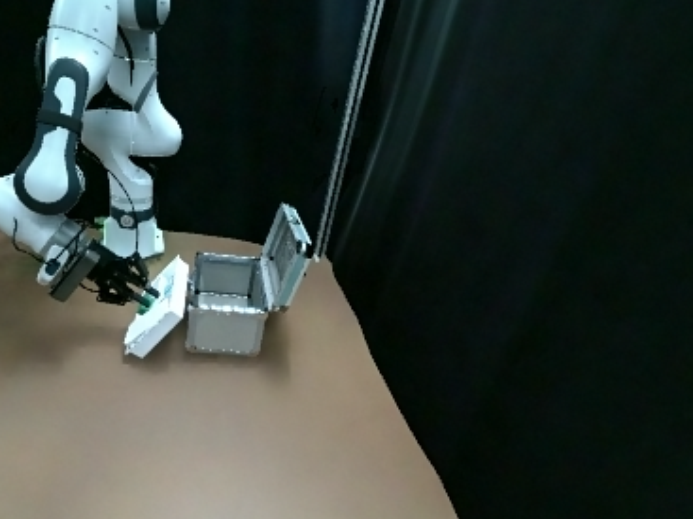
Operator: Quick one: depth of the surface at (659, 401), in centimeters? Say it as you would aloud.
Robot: Forty-two centimetres
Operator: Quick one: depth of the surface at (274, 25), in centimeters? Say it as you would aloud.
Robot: One hundred twelve centimetres
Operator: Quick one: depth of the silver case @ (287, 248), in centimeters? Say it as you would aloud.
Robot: Eighty-eight centimetres
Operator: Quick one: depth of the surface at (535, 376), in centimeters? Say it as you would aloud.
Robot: Fifty-six centimetres
